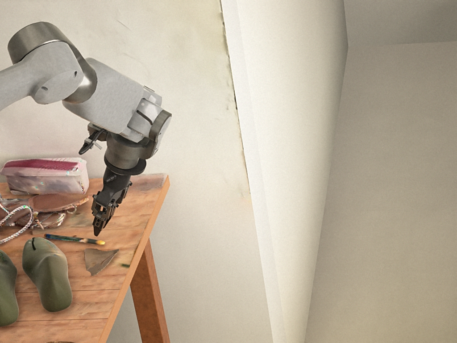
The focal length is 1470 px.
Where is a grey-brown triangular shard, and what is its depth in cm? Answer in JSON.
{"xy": [101, 257], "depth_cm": 279.4}
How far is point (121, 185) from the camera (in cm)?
271.9
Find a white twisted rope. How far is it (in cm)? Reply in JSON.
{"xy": [27, 224], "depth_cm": 291.1}
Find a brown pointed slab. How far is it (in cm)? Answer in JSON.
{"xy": [49, 204], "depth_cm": 295.6}
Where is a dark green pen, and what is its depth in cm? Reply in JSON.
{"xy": [68, 239], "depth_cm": 286.2}
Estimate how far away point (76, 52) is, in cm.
233.9
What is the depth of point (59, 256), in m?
2.748
